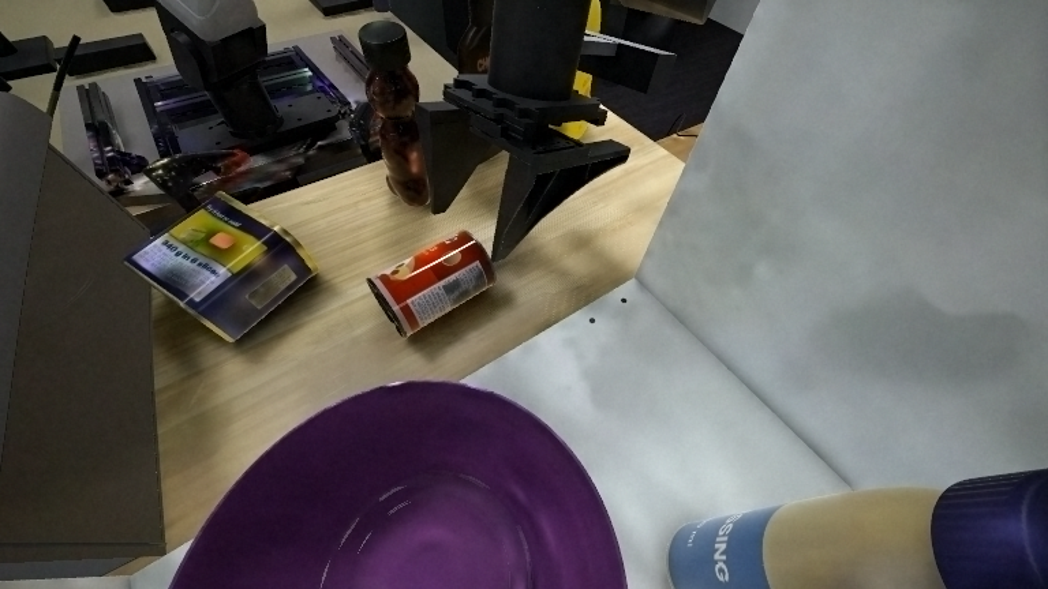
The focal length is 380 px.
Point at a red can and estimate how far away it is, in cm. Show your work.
Position in the image: (429, 281)
Endpoints: (383, 310), (484, 249)
Size in pixels = sqrt((484 - 383)^2 + (310 - 249)^2) = 118 px
Real size: about 9.5 cm
Depth = focal length * real size / size in pixels = 380 * 9.5 / 118 = 30.6 cm
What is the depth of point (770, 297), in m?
0.21
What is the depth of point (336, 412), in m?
0.17
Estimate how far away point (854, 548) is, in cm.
9.0
